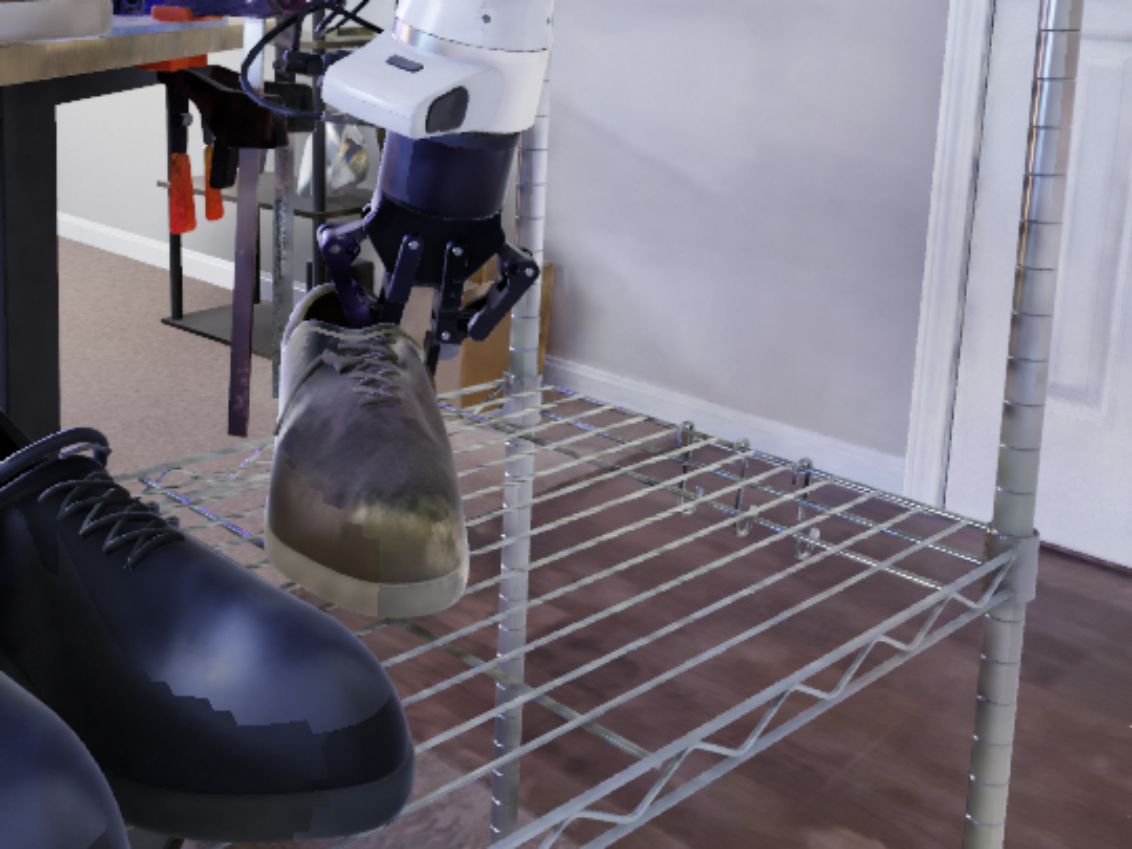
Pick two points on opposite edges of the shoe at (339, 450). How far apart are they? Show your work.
Actual size ~ 9.3 cm
Edge pixels: (275, 450), (452, 450)
Size in the image = 452 - 275 = 177 px
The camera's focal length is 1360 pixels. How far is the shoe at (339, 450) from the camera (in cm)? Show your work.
Depth = focal length * actual size / size in the image = 1360 * 9.3 / 177 = 71.5 cm
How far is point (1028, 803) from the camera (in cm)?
152.3
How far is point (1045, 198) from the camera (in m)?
0.722
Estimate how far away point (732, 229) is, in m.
2.577
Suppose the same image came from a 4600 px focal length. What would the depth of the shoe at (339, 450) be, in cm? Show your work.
Depth = focal length * actual size / size in the image = 4600 * 9.3 / 177 = 241.7 cm
